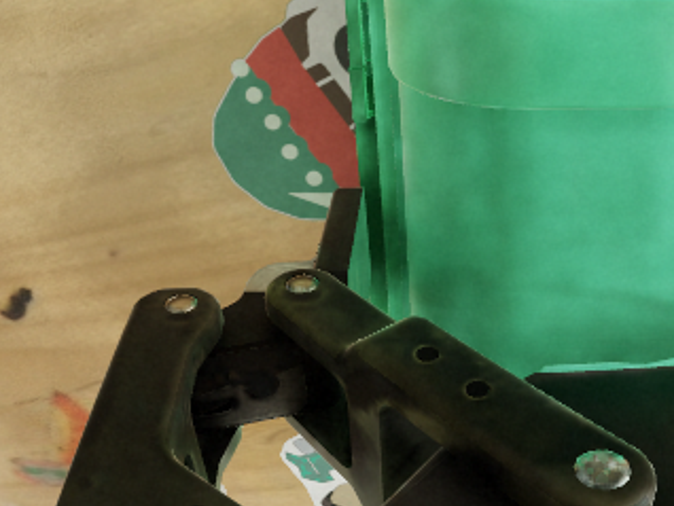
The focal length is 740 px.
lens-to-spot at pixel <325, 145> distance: 21.3 centimetres
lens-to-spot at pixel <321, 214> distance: 22.5 centimetres
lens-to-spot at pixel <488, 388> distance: 8.3 centimetres
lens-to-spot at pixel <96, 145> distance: 22.2 centimetres
